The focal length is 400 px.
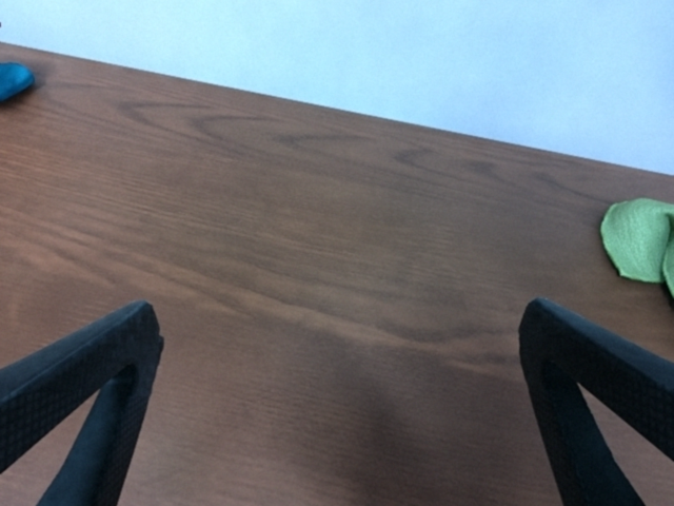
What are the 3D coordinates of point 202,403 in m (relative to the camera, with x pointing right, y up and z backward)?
(-0.082, -0.092, -0.245)

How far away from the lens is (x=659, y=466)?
0.249 m

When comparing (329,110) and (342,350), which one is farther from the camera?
(329,110)

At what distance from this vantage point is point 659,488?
9.44 inches

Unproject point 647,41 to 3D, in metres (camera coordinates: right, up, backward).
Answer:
(0.326, 0.222, -0.422)

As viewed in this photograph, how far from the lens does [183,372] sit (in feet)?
0.846

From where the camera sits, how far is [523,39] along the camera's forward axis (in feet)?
1.454

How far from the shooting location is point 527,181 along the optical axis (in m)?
0.462

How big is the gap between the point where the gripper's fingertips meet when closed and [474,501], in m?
0.189

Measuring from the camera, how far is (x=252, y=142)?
0.456 metres

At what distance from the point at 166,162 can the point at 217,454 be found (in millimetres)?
297

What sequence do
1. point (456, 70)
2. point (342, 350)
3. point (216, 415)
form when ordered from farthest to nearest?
point (456, 70), point (342, 350), point (216, 415)

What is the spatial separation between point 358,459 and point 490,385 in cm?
10.6

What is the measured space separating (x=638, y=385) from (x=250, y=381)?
23.0cm

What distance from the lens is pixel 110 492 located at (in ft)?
0.266

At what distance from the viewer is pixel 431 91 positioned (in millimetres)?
501

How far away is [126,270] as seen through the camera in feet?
1.017

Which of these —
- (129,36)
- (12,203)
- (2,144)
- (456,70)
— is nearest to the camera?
(12,203)

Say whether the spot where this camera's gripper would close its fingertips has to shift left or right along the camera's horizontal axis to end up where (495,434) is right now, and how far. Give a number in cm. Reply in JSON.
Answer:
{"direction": "right", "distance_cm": 9.9}

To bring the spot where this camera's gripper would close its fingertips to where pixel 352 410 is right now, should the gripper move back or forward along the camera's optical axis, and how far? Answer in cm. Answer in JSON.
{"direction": "forward", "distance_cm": 15.2}

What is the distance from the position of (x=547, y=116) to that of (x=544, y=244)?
7.88 inches

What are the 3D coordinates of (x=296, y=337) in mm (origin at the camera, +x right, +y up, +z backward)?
(-29, -60, -285)

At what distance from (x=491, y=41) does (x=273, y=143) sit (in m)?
0.270

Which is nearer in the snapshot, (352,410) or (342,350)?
(352,410)

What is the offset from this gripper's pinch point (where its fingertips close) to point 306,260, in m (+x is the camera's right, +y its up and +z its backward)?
(-0.026, 0.010, -0.237)

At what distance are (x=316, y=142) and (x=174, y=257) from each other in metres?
0.225

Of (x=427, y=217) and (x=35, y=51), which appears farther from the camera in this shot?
(x=35, y=51)
